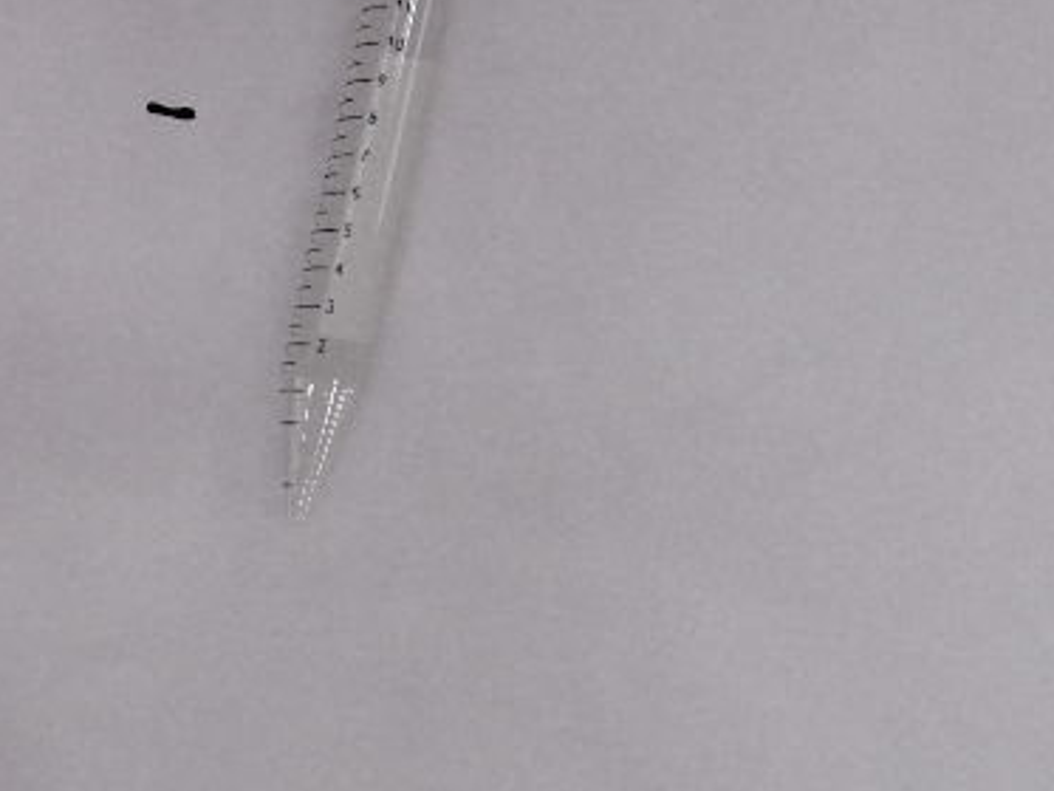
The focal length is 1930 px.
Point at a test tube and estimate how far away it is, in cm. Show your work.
Location: (411, 63)
Endpoints: (322, 188), (417, 209)
Span in the image = √((417 - 322)² + (209 - 188)²) = 97 px
True span ≈ 1.6 cm
Depth = focal length · true span / span in the image = 1930 · 1.6 / 97 = 31.8 cm
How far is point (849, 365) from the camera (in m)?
0.314
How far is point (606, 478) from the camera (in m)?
0.314
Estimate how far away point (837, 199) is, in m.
0.319
